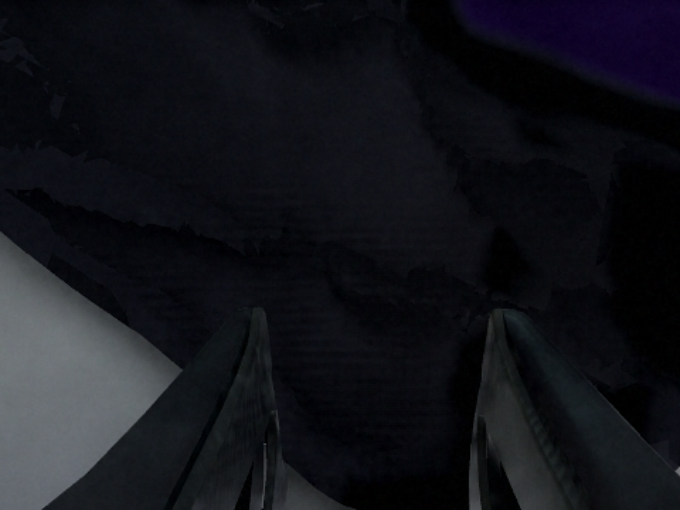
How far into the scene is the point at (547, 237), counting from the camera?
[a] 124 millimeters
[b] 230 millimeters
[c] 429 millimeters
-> a
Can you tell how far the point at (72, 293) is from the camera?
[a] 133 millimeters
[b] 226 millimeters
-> a
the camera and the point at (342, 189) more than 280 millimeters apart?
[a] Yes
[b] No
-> b
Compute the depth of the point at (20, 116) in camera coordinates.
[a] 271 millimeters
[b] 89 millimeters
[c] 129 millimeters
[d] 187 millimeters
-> c
